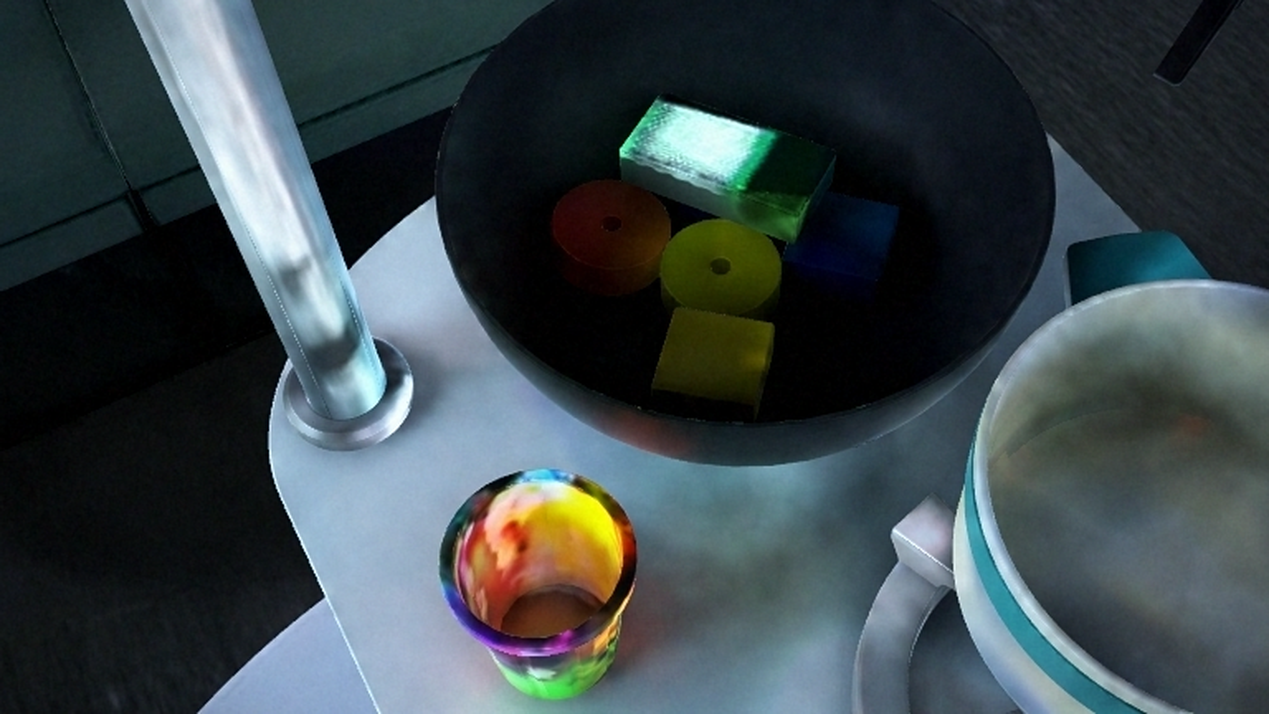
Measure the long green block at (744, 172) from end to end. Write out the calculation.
True span ≈ 6.2 cm
Opposite edges: (631, 132), (820, 199)
Span in pixels = sqrt((820 - 631)^2 + (199 - 132)^2) = 201 px
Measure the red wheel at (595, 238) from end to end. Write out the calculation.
True span ≈ 3.6 cm
Opposite edges: (550, 238), (669, 238)
Span in pixels = 669 - 550 = 119 px
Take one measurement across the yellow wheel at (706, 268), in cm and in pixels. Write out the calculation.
True span ≈ 3.7 cm
Opposite edges: (659, 267), (781, 271)
Span in pixels = sqrt((781 - 659)^2 + (271 - 267)^2) = 122 px
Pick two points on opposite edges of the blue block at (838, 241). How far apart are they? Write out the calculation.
True span ≈ 3.2 cm
Opposite edges: (827, 295), (849, 196)
Span in pixels = sqrt((849 - 827)^2 + (295 - 196)^2) = 101 px
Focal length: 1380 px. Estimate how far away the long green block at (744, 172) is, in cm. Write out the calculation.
Depth = focal length * true span / span in pixels = 1380 * 6.2 / 201 = 42.6 cm
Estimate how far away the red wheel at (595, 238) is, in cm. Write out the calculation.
Depth = focal length * true span / span in pixels = 1380 * 3.6 / 119 = 41.7 cm
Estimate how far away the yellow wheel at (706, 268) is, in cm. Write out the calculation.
Depth = focal length * true span / span in pixels = 1380 * 3.7 / 122 = 41.9 cm
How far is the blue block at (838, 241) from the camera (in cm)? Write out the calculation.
Depth = focal length * true span / span in pixels = 1380 * 3.2 / 101 = 43.7 cm
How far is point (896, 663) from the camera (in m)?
0.387
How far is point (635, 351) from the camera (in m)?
0.419
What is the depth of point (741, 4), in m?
0.443
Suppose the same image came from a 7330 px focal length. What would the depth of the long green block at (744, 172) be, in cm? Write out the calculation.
Depth = focal length * true span / span in pixels = 7330 * 6.2 / 201 = 226.1 cm
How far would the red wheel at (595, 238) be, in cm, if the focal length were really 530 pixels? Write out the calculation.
Depth = focal length * true span / span in pixels = 530 * 3.6 / 119 = 16.0 cm
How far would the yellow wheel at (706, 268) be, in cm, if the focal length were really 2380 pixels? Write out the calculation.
Depth = focal length * true span / span in pixels = 2380 * 3.7 / 122 = 72.2 cm
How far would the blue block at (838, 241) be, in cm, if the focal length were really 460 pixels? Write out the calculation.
Depth = focal length * true span / span in pixels = 460 * 3.2 / 101 = 14.6 cm
